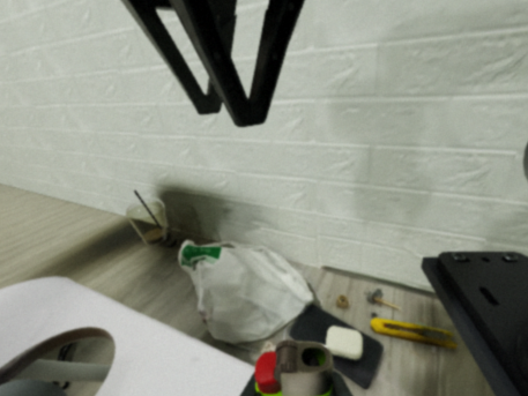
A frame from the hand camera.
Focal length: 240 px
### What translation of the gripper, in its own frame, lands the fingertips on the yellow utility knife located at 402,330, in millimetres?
The fingertips will meet the yellow utility knife located at 402,330 after a gripper-frame move of 188 mm to the right, 233 mm down and 300 mm forward.

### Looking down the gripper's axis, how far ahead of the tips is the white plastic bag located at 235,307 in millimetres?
The white plastic bag located at 235,307 is 311 mm ahead.

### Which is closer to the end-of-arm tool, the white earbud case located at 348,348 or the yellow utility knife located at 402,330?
The white earbud case is the closer one.

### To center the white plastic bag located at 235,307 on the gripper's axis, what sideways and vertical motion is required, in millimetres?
To center the white plastic bag located at 235,307 on the tool axis, the gripper moves 107 mm to the left and 196 mm down.

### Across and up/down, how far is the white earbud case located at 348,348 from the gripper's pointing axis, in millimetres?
To center the white earbud case located at 348,348 on the tool axis, the gripper moves 84 mm to the right and 230 mm down.

